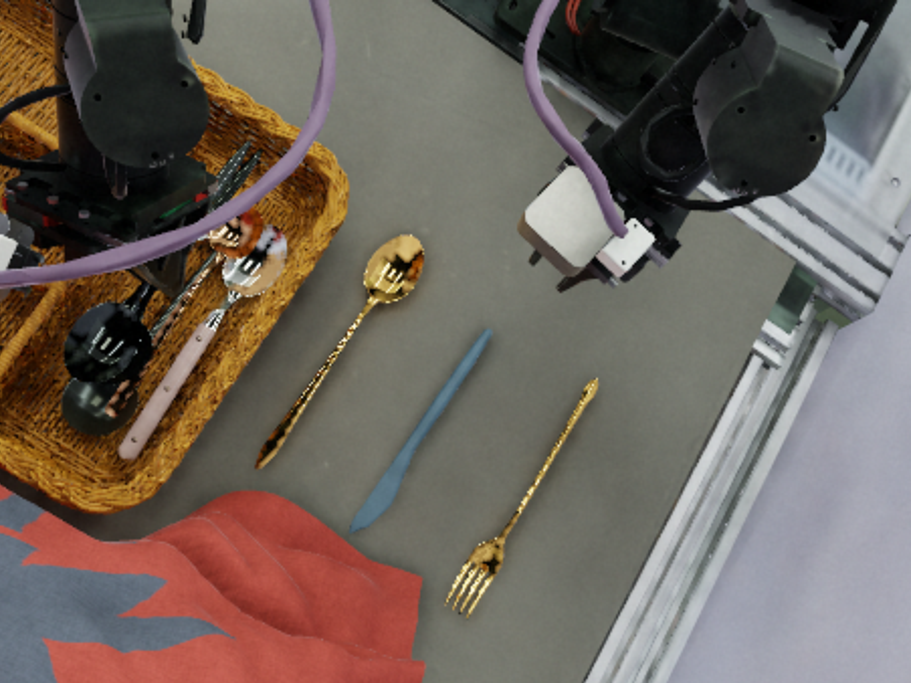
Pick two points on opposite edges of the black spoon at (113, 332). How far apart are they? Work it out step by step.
Actual size ≈ 3.8 cm
Endpoints: (90, 309), (135, 354)
Apparent size = √((135 − 90)² + (354 − 309)²) = 64 px
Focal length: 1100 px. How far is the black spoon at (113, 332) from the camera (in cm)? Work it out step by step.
Depth = focal length × actual size / apparent size = 1100 × 3.8 / 64 = 65.3 cm
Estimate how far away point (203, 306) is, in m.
0.781
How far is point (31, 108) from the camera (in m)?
0.786
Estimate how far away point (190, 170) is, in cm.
62.8
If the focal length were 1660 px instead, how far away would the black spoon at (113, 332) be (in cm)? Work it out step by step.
Depth = focal length × actual size / apparent size = 1660 × 3.8 / 64 = 98.6 cm
